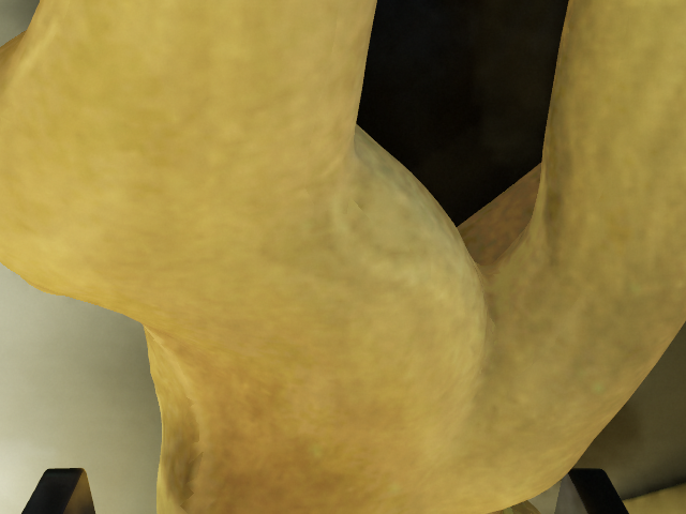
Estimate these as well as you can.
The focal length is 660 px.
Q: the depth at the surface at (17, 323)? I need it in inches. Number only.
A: 6.2
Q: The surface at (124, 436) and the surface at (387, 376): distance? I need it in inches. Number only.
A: 5.0
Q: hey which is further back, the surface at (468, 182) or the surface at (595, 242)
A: surface at (468, 182)
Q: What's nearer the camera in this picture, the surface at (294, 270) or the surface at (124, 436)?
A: surface at (294, 270)
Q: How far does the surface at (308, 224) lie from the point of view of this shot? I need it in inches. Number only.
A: 2.9
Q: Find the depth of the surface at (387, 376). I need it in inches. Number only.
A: 3.4
